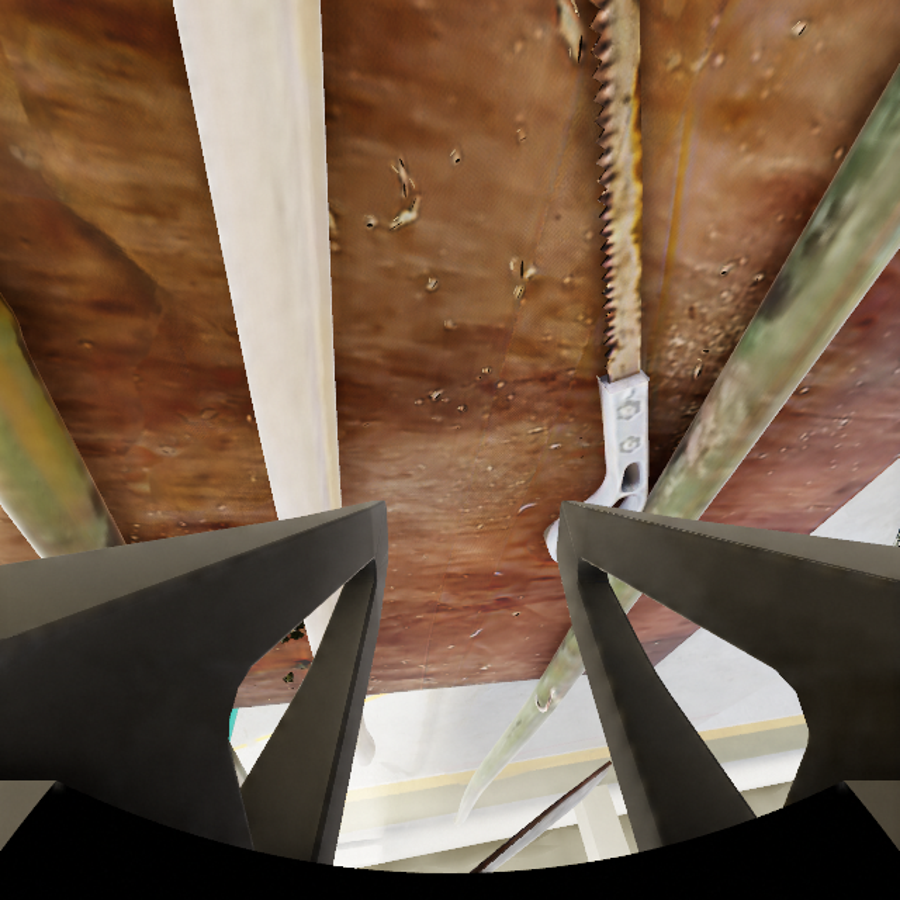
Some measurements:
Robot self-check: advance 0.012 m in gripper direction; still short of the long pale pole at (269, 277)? Yes
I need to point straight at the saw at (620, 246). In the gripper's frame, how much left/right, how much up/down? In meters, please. Right 0.052 m and up 0.067 m
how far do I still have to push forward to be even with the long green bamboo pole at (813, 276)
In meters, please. 0.067 m
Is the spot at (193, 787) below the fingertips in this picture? Yes
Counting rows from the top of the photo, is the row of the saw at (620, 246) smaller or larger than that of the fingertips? Smaller
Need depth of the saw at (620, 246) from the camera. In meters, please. 0.138 m
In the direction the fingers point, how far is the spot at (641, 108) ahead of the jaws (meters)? 0.061 m
